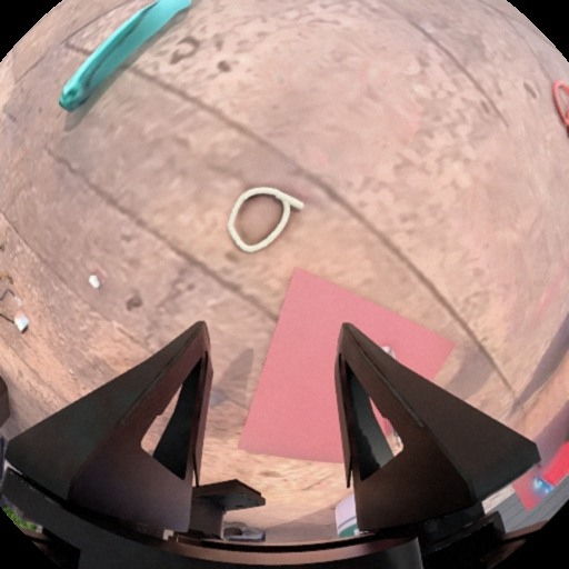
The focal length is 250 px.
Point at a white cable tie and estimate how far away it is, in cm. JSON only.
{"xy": [289, 201], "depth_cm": 16.4}
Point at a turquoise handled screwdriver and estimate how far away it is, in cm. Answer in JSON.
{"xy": [83, 87], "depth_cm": 10.7}
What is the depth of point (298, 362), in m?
0.209
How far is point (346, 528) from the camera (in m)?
0.266
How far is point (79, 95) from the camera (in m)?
0.109
